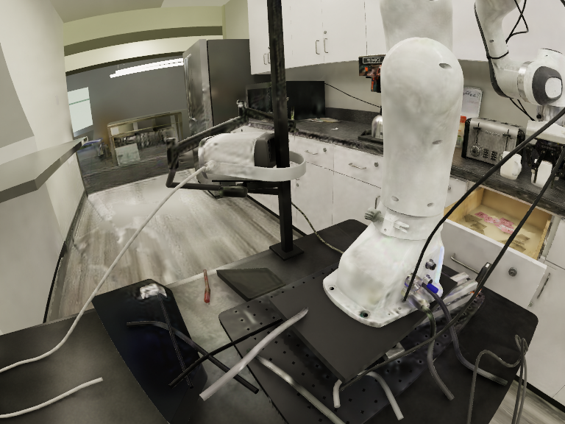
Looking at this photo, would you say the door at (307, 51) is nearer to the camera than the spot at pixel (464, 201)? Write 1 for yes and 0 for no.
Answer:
0
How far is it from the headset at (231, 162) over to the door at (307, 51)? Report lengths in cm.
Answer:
They're about 174.2 centimetres apart.
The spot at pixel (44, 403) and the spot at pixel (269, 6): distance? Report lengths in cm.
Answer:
I get 83.2 centimetres.
